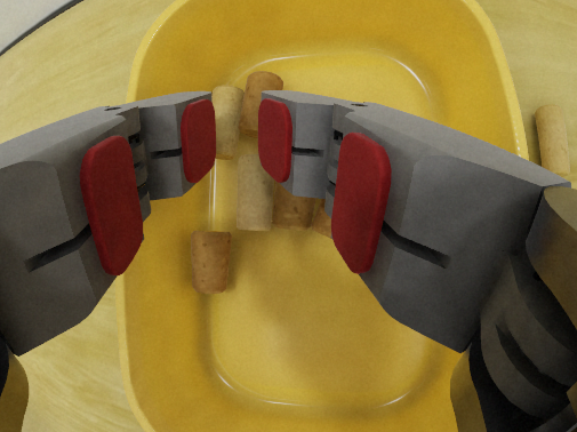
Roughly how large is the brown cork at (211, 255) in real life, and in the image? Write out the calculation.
True size: about 3.4 cm
Endpoints: (211, 230), (211, 293)
Apparent size = 293 - 230 = 63 px
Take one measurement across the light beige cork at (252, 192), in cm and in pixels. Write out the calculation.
True size: about 1.8 cm
Endpoints: (237, 192), (272, 193)
Apparent size = sqrt((272 - 237)^2 + (193 - 192)^2) = 35 px
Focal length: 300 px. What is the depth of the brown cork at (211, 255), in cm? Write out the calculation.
Distance = focal length * true size / apparent size = 300 * 3.4 / 63 = 16.2 cm
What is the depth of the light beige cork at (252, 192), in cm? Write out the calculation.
Distance = focal length * true size / apparent size = 300 * 1.8 / 35 = 15.4 cm
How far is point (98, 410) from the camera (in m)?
0.196
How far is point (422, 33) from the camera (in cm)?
12.5
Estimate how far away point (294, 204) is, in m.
0.143
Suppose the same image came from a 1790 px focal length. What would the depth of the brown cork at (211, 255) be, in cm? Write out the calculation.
Distance = focal length * true size / apparent size = 1790 * 3.4 / 63 = 96.6 cm
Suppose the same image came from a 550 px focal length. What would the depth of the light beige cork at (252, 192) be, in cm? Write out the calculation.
Distance = focal length * true size / apparent size = 550 * 1.8 / 35 = 28.3 cm
